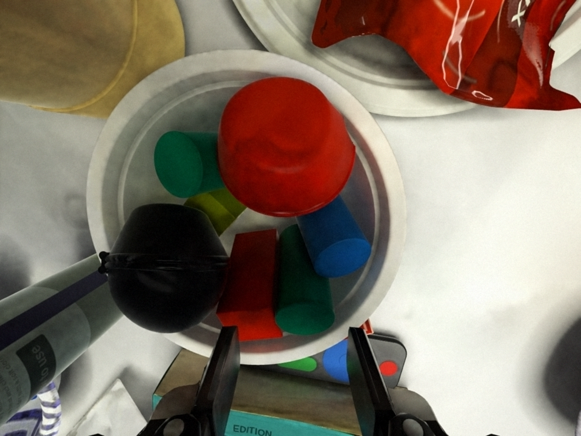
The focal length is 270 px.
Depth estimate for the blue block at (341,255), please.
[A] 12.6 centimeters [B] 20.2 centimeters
A

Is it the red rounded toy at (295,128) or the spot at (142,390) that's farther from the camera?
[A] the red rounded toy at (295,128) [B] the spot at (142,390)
B

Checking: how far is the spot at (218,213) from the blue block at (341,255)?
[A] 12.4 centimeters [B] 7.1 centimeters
B

